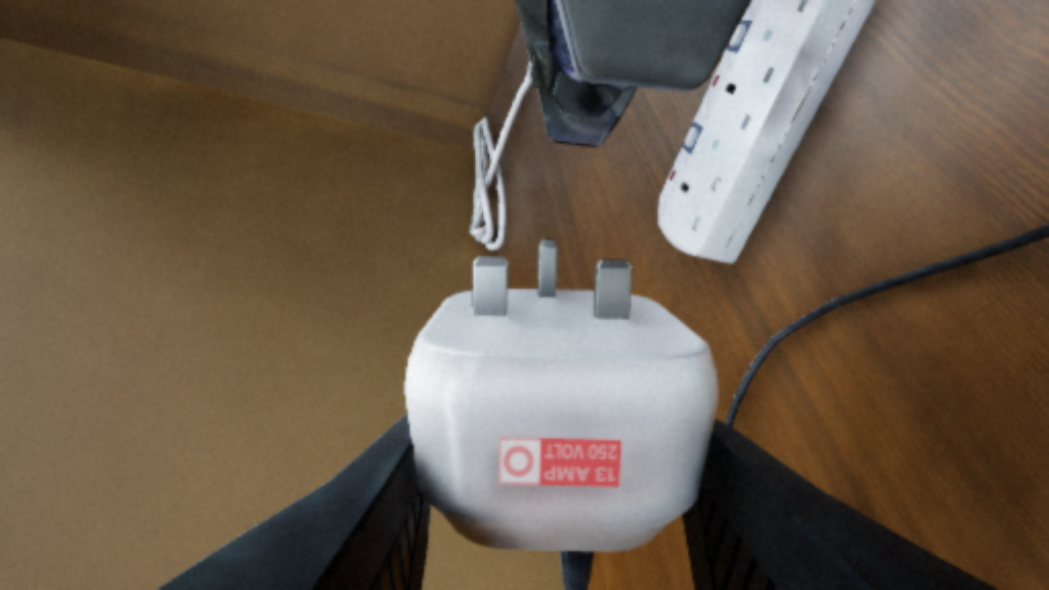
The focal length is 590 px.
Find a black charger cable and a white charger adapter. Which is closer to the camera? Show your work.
Black charger cable: at (1033, 236), depth ≈ 17.7 cm
White charger adapter: at (496, 363), depth ≈ 8.2 cm
Depths: 8.2 < 17.7
Closer to the camera: white charger adapter
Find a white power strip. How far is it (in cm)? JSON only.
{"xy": [730, 164], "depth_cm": 28.6}
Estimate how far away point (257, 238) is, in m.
0.555
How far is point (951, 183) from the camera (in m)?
0.213
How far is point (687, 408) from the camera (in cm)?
8.4
